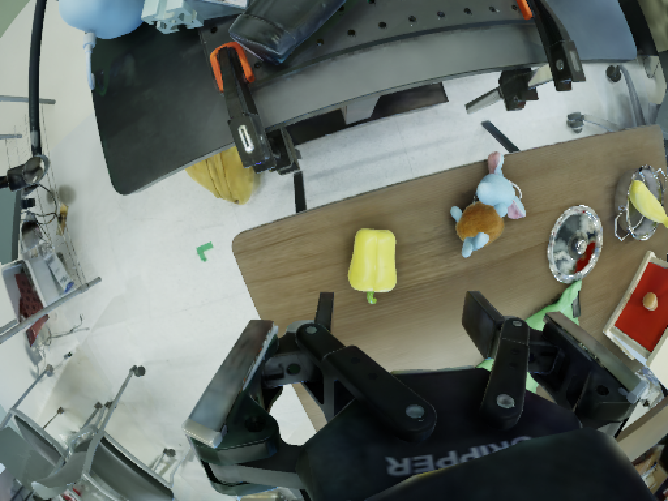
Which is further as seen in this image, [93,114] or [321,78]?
[93,114]

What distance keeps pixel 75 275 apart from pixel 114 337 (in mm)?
366

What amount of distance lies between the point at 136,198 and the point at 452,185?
1158mm

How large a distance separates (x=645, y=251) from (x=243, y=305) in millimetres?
1172

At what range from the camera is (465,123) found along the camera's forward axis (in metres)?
0.90

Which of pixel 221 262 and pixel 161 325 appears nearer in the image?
pixel 221 262

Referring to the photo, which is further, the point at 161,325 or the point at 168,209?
the point at 161,325

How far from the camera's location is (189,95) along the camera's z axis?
8.64 inches

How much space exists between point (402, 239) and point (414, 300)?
70mm

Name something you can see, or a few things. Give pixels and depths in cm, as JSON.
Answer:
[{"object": "plush toy", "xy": [497, 193], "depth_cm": 24.8}, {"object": "yellow pepper", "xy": [375, 266], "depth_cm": 27.0}, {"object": "metal pot lid", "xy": [568, 255], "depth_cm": 29.5}, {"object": "yellow banana", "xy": [638, 193], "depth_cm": 23.6}]

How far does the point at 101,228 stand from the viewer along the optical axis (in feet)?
3.46

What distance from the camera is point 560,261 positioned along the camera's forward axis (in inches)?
11.81

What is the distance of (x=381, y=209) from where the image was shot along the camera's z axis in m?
0.30

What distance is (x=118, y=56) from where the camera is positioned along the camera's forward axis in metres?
0.21

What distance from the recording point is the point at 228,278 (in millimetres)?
1083

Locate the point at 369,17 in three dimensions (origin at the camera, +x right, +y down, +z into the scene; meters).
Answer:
(0.028, -0.180, 0.188)

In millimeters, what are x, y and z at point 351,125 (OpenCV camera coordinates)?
(54, -381, 884)

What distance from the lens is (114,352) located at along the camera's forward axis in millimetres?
1237
